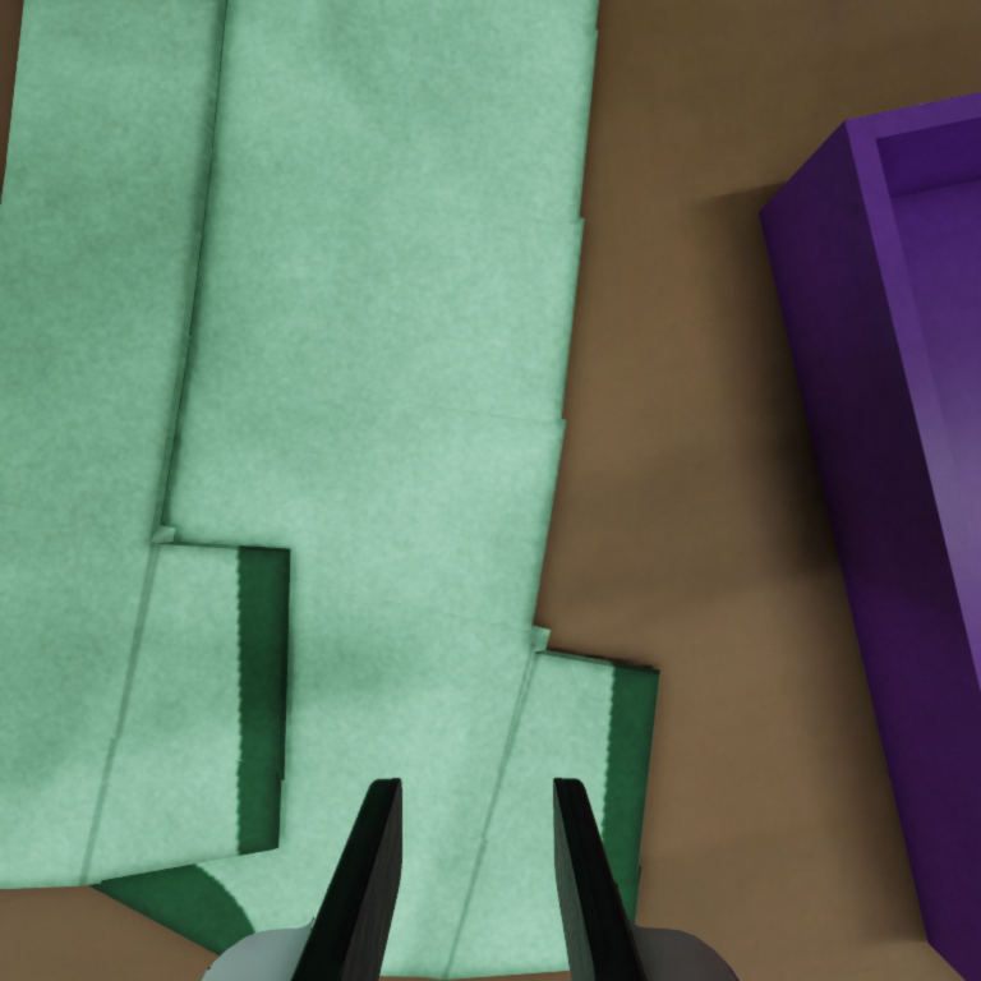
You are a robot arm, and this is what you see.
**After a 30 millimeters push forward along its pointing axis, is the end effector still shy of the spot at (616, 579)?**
Yes

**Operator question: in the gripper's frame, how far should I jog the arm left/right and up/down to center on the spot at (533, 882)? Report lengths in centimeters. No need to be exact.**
It's 2 centimeters right and 8 centimeters down in the gripper's frame.

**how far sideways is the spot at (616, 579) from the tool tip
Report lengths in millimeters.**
It comes to 53 millimeters right.

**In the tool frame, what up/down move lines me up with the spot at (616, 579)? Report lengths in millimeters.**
It's 37 millimeters up.

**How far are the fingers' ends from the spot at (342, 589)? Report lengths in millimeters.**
92 millimeters from the fingertips.

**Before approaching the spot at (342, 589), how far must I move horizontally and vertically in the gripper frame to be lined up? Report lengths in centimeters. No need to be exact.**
Shift 5 centimeters left and 3 centimeters up.

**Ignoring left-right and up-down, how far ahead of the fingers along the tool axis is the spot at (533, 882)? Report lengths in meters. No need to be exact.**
Looks like 0.07 meters.

